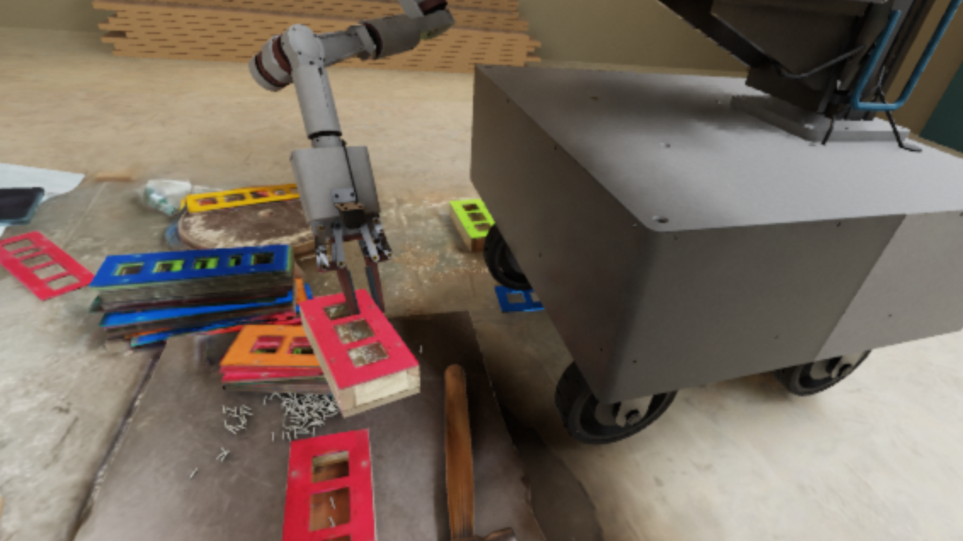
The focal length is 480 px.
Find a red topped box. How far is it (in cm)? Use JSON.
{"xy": [356, 361], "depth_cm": 54.6}
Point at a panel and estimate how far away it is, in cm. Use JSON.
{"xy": [126, 295], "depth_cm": 69.1}
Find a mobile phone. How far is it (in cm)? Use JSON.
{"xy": [7, 206], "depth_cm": 96.3}
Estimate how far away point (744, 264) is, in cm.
41.5
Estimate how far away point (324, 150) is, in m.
0.559
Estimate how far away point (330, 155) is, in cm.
56.3
